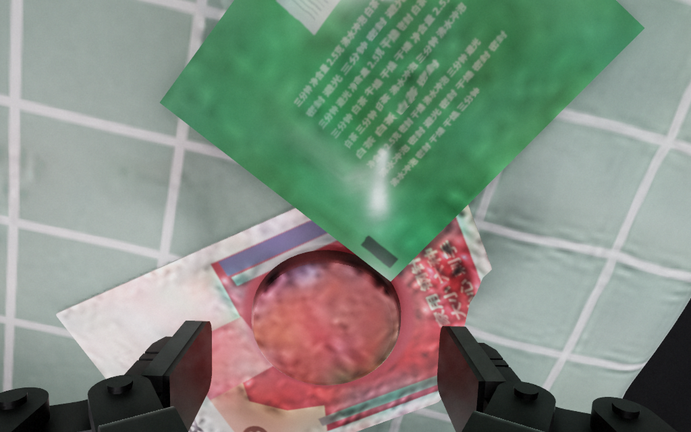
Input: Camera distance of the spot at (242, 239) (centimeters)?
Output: Roughly 15.6 centimeters.
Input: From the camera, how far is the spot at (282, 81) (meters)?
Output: 0.134 meters from the camera.
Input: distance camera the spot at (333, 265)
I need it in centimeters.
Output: It's 15.2 centimeters away.
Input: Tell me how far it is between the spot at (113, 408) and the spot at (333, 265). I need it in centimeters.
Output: Roughly 7.5 centimeters in a straight line.
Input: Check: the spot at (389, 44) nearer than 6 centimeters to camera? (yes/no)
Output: no
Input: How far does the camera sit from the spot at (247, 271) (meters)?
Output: Close to 0.160 meters.
